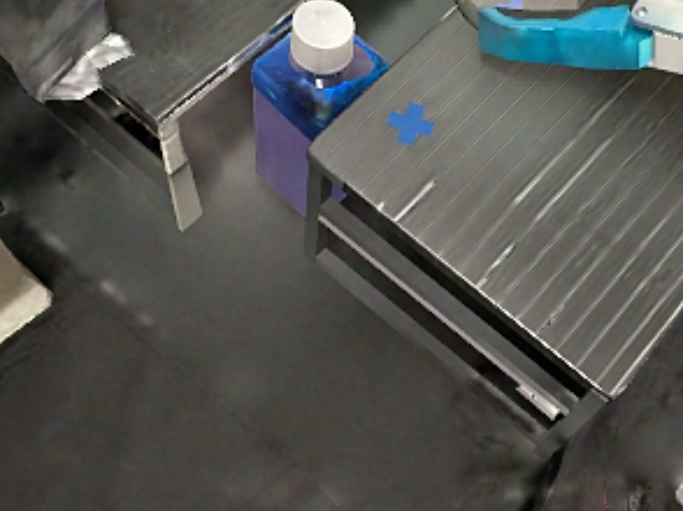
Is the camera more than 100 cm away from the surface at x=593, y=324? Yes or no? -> No
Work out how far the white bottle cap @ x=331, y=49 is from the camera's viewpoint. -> 62.5 cm
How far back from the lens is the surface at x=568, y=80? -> 66.5 cm
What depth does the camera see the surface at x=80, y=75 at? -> 64.1 cm
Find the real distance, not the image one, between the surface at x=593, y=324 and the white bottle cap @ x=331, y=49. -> 23.6 cm
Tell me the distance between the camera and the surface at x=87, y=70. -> 64.3 cm
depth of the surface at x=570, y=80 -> 66.5 cm
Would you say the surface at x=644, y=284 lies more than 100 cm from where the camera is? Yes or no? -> No
